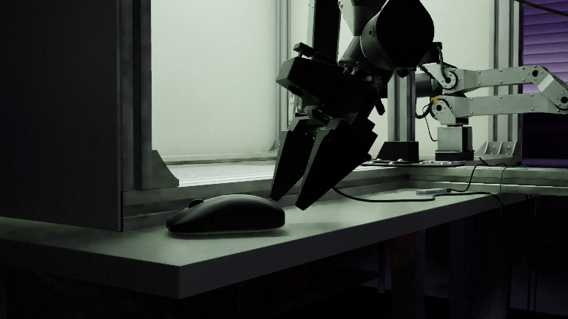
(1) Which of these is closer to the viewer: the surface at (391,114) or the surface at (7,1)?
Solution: The surface at (7,1) is closer.
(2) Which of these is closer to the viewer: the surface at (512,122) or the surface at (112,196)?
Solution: The surface at (112,196) is closer.
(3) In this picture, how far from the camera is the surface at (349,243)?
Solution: 687 millimeters.
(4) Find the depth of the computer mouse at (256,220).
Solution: Approximately 632 millimeters.
